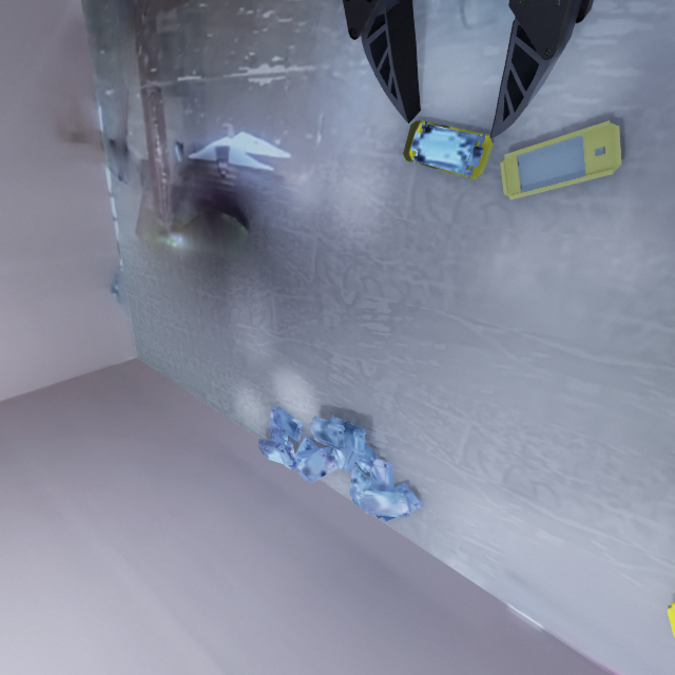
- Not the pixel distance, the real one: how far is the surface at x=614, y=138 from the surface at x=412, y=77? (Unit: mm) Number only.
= 130
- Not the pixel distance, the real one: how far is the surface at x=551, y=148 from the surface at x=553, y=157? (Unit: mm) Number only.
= 6
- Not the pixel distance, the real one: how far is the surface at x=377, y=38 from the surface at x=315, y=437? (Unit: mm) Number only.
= 343
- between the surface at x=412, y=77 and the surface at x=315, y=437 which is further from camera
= surface at x=315, y=437
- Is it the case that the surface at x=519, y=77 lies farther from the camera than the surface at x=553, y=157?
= no
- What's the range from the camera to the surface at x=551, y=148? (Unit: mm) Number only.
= 236
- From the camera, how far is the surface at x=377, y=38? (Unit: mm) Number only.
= 240
